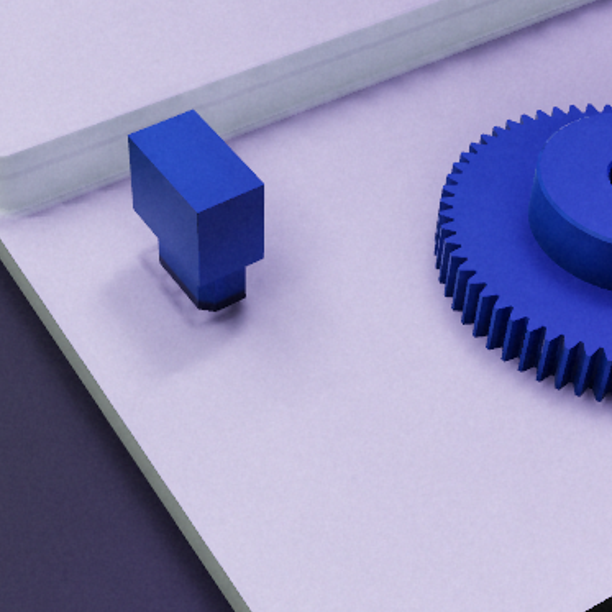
How much farther from the viewer is the spot at x=433, y=169 than the spot at x=130, y=496, in meters? Digits only. Answer: 0.043
Which is closer: the spot at x=581, y=2, the spot at x=519, y=279? Answer: spot at x=519, y=279
For my depth test, please say which of the spot at x=384, y=137 and the small blue block located at x=200, y=210 is the farther object. Answer: spot at x=384, y=137
camera to the spot at x=517, y=363 distance pls
Give it in meters. Digits only. Answer: 0.231
Check: the spot at x=535, y=23 nearer than 0.7 metres to camera? True or false? Answer: True
